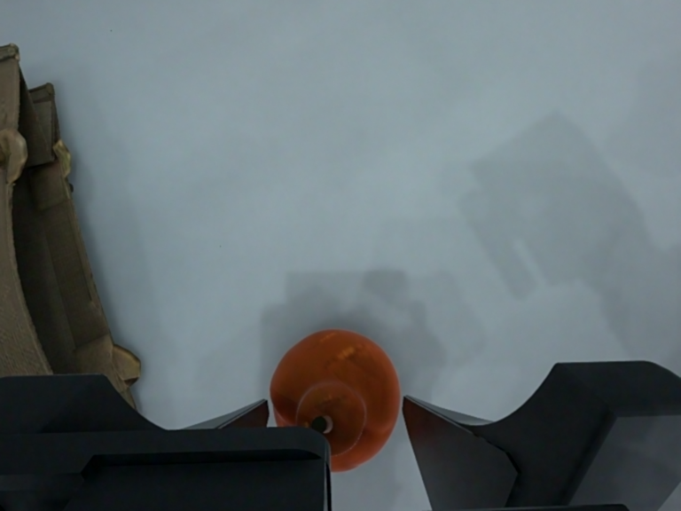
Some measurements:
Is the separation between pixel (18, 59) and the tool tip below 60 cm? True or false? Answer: true
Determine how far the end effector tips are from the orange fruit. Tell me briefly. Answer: The orange fruit lies roughly 1.6 cm from the fingertips.
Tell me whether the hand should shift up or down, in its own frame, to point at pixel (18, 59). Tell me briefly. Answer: Go up.
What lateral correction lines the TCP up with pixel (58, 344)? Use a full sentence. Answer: The side offset from the fingertips to pixel (58, 344) works out to 20.8 cm to the left.
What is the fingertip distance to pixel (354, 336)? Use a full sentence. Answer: Measured at the fingertips, my distance to pixel (354, 336) is 4.2 cm.
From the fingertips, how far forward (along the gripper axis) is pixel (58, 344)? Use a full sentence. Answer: For the fingertips to be even with pixel (58, 344), the arm must advance 6.3 cm.
